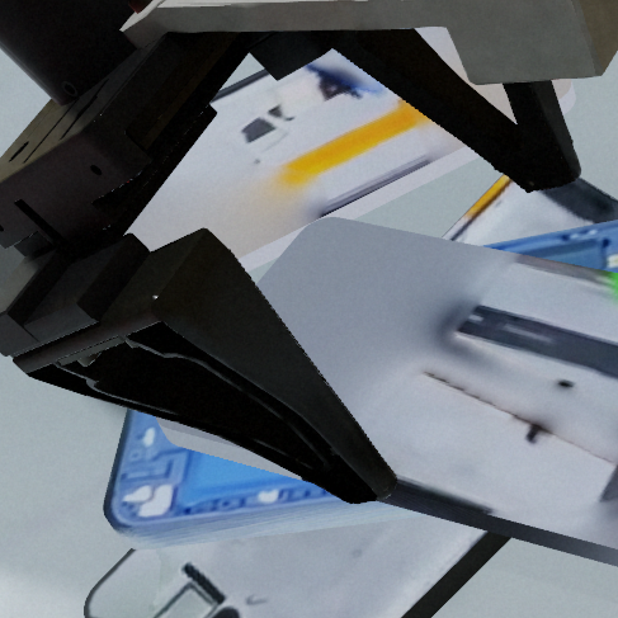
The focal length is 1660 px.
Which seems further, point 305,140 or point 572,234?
point 305,140

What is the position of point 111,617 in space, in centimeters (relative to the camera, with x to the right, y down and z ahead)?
(-4.6, 7.2, 38.8)

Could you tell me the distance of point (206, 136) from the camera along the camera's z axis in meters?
0.512

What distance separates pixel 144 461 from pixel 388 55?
0.115 m

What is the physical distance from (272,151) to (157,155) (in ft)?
0.585

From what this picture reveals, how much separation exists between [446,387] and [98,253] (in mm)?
98

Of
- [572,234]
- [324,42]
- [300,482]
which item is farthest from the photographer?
[572,234]

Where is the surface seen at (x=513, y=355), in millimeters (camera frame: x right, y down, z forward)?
(47, 11, 381)

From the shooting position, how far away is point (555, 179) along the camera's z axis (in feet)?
1.280

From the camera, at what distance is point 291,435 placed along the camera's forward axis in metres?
0.345

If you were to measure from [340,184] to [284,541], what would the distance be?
0.127 metres

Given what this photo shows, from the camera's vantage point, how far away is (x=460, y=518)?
36.0cm

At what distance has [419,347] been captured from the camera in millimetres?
393

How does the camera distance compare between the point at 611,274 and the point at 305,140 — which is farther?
the point at 305,140

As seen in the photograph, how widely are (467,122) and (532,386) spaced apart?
0.214 feet

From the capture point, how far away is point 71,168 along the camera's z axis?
30.3cm

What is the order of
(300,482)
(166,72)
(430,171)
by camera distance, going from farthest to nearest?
(430,171) → (300,482) → (166,72)

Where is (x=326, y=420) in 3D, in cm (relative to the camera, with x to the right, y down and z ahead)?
(0.3, 2.2, 32.5)

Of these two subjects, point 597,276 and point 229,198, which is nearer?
point 597,276

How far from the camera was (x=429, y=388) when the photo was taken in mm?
382

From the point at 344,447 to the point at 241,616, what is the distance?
6.6 centimetres

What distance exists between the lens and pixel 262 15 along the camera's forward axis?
288mm

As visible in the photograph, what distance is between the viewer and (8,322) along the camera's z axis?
0.326m
